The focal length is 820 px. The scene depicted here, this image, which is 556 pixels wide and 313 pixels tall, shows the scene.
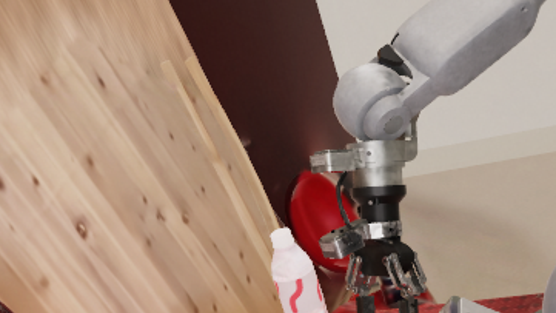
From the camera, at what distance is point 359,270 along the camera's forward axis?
40.60 inches

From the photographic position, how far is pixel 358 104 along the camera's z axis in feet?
3.234

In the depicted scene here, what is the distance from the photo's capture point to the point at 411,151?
1.035 m

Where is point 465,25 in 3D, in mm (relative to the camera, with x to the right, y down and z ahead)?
(225, -156, 977)

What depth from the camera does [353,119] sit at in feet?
3.260

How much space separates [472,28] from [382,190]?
0.220 meters

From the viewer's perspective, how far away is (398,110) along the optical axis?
983 millimetres

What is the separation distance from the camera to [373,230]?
3.230 ft

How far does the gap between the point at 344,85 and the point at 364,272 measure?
23.6 cm

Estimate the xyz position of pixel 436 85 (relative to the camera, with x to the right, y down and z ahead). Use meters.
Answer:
(0.193, -0.086, 0.988)

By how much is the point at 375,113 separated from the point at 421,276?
0.204 metres

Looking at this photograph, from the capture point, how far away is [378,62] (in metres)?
1.032

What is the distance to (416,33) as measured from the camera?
1005 millimetres

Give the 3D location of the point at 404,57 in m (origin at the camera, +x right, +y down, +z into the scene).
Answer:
(0.157, -0.122, 1.016)

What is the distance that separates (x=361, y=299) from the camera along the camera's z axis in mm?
1037

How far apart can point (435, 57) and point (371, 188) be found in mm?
174
